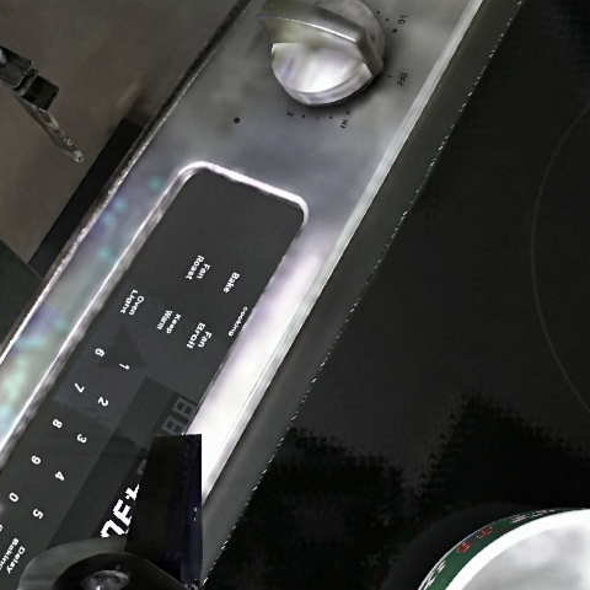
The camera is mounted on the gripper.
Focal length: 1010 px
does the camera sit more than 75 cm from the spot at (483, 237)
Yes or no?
No.
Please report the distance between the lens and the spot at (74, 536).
42.6 cm.
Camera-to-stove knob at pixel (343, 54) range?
43.6 cm.
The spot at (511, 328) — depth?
42.0 cm.
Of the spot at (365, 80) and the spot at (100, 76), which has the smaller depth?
The spot at (365, 80).
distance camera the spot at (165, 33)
142.4 cm.
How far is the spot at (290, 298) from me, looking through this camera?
42.0 cm.
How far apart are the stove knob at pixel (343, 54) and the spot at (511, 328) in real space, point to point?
13.8 cm.
